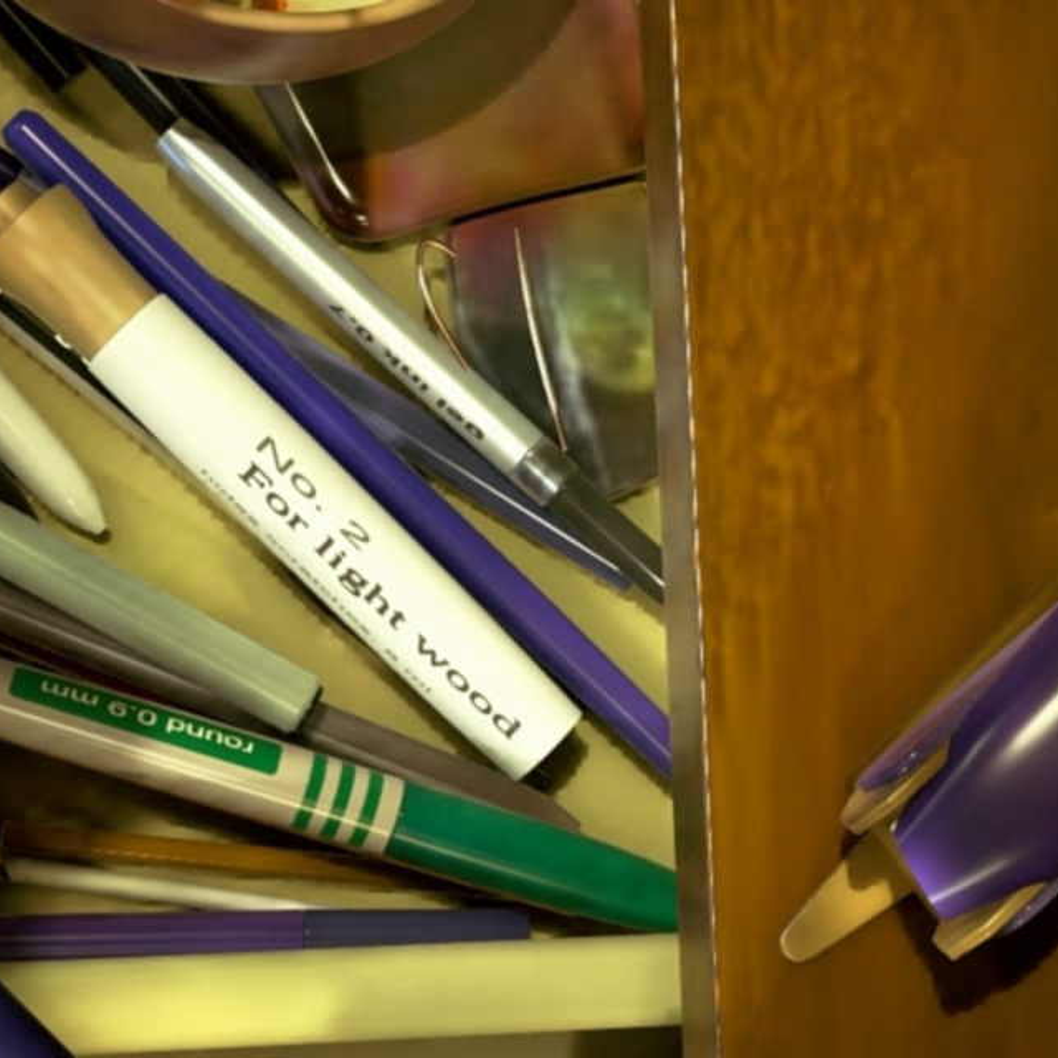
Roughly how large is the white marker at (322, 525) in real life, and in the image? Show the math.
Actual size ~ 9.2 cm
Endpoints: (122, 327), (551, 750)
Apparent size = sqrt((551 - 122)**2 + (750 - 327)**2) = 602 px
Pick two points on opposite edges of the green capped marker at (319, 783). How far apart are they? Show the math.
Actual size ~ 1.2 cm
Endpoints: (304, 833), (328, 755)
Apparent size = sqrt((328 - 304)**2 + (833 - 755)**2) = 82 px
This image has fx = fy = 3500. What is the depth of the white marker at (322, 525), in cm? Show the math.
Distance = focal length * actual size / apparent size = 3500 * 9.2 / 602 = 53.5 cm
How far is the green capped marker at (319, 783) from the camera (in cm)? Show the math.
Distance = focal length * actual size / apparent size = 3500 * 1.2 / 82 = 51.2 cm
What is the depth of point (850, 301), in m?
0.463
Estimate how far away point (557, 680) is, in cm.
55.7
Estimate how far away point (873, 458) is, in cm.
46.1
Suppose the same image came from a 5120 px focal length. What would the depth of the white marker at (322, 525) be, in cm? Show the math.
Distance = focal length * actual size / apparent size = 5120 * 9.2 / 602 = 78.2 cm
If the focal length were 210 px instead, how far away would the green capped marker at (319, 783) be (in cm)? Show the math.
Distance = focal length * actual size / apparent size = 210 * 1.2 / 82 = 3.1 cm
